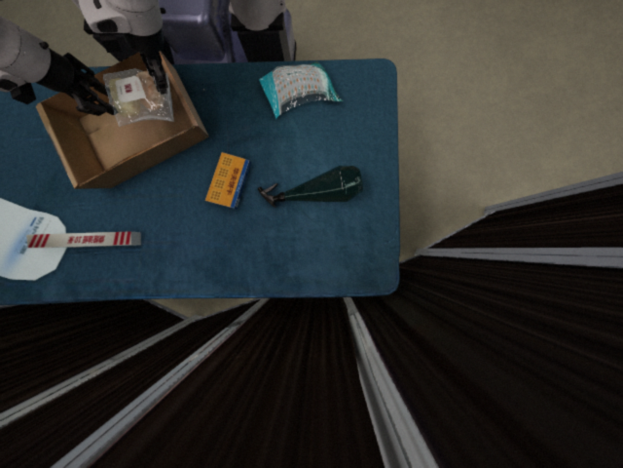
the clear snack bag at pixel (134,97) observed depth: 65 centimetres
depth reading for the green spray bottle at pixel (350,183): 72 centimetres
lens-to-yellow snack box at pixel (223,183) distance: 81 centimetres
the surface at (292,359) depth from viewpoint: 56 centimetres
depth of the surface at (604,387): 26 centimetres
